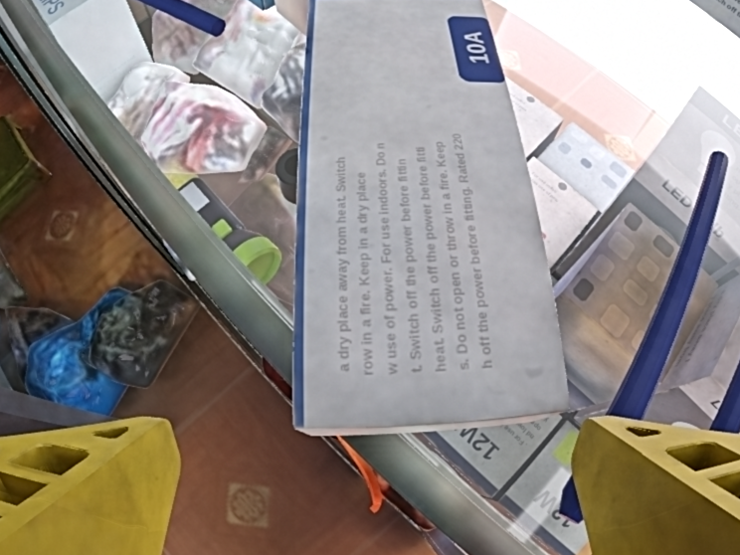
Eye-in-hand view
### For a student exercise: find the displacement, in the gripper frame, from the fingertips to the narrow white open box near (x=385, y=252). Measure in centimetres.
right: 0.2 cm / up: 2.9 cm / forward: 3.2 cm

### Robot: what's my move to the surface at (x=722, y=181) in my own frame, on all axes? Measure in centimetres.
right: 12.3 cm / up: 3.8 cm / forward: 7.0 cm

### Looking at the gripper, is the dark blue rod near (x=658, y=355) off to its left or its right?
right

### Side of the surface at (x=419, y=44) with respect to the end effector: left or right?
right

